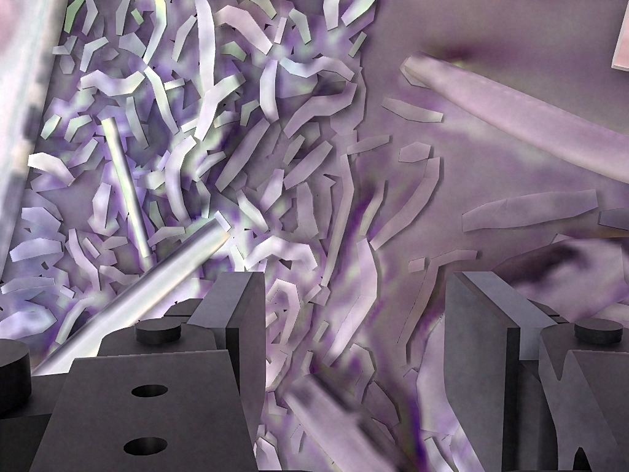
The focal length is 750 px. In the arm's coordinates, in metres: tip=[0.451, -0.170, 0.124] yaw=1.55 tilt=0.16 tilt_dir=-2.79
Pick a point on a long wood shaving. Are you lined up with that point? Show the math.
Long wood shaving: at (117, 149)
Spot straight below the gripper: (358, 289)
Error right in the image: about -0.082 m
Error up in the image: about 0.046 m
Image right, in the arm's axes = (cos(yaw), sin(yaw)) = (cos(1.55), sin(1.55)) = (0.021, 1.000)
Image up, in the arm's axes = (-sin(yaw), cos(yaw)) = (-1.000, 0.021)
Move = error right * image right + error up * image up = -0.082 * (0.021, 1.000) + 0.046 * (-1.000, 0.021) = (-0.048, -0.081) m
Goal = tip + move = (0.451, -0.170) + (-0.048, -0.081) = (0.403, -0.251) m
Length of the move = sqrt((-0.048)^2 + (-0.081)^2) = 0.094 m
Lined up (within 0.02 m)? 0.094 >= 0.02, so no
